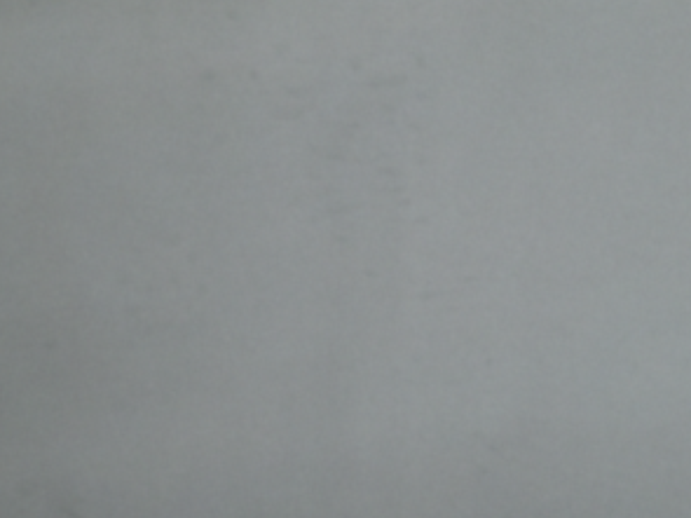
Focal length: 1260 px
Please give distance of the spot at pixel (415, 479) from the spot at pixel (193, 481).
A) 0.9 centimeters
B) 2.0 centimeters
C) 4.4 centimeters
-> C
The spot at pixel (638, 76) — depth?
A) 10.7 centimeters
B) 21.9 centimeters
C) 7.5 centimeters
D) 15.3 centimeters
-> B
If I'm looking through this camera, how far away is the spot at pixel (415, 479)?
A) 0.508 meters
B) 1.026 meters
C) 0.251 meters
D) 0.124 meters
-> C
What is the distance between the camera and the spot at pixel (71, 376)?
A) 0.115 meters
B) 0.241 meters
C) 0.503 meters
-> B
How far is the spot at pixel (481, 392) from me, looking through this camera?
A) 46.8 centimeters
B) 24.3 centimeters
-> B
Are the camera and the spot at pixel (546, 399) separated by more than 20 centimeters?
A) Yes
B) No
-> A
